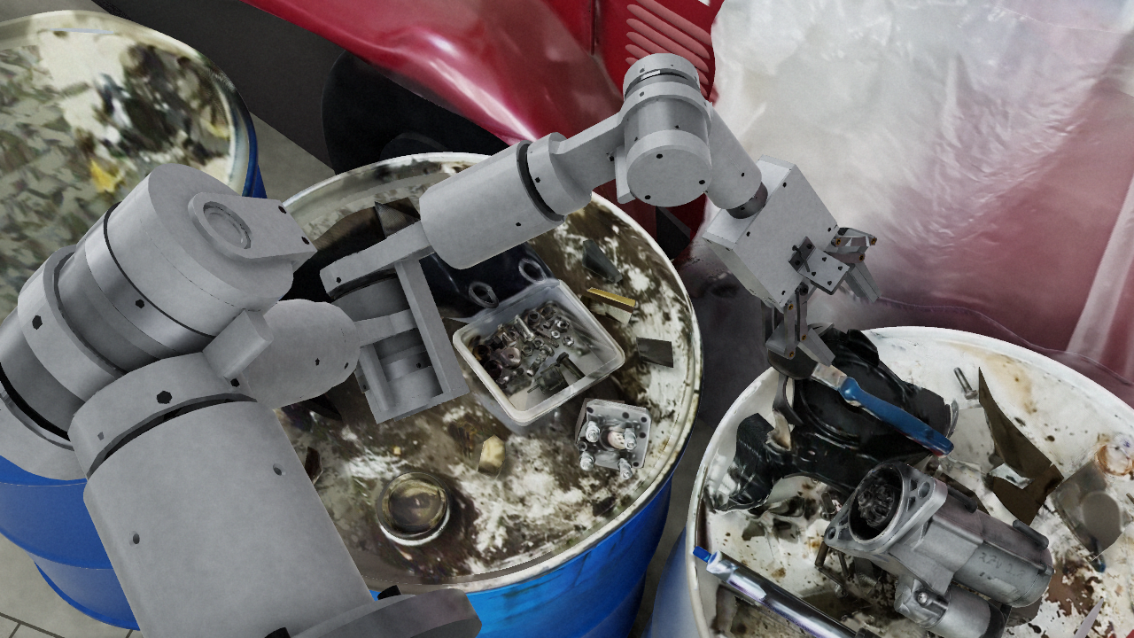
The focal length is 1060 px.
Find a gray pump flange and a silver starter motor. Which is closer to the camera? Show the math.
Gray pump flange: pixel (601, 439), depth ≈ 111.4 cm
Silver starter motor: pixel (887, 525), depth ≈ 99.4 cm
Compare the depths: 99.4 < 111.4
Closer to the camera: silver starter motor
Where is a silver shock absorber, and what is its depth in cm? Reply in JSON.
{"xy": [741, 574], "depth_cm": 104.7}
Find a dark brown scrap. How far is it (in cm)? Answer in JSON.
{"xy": [1021, 509], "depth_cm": 113.6}
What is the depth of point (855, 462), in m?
1.090
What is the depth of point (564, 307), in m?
1.231
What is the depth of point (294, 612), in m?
0.435
